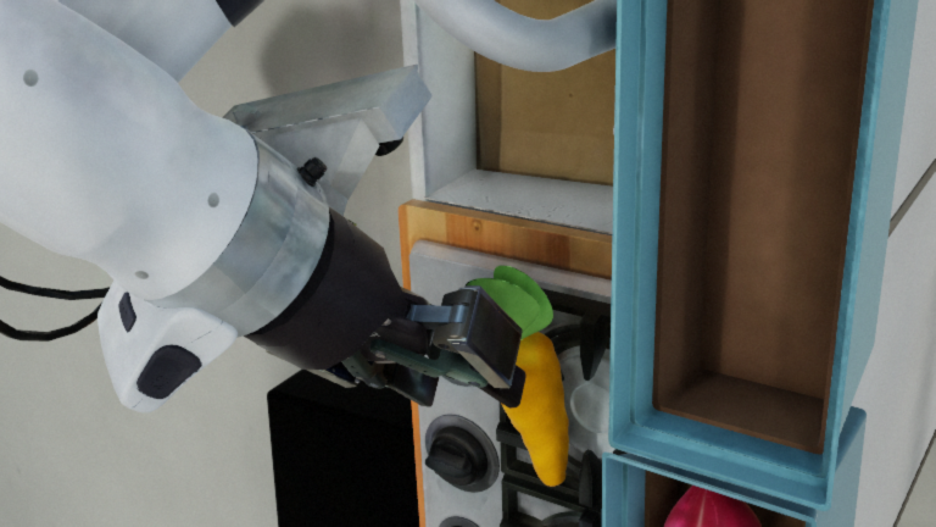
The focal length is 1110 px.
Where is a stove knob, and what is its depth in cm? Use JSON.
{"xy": [452, 445], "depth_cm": 74.7}
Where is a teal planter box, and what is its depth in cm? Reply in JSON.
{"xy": [748, 300], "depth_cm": 50.2}
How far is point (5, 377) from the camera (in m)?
2.20
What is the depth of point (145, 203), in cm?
42.8
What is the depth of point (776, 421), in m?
0.49
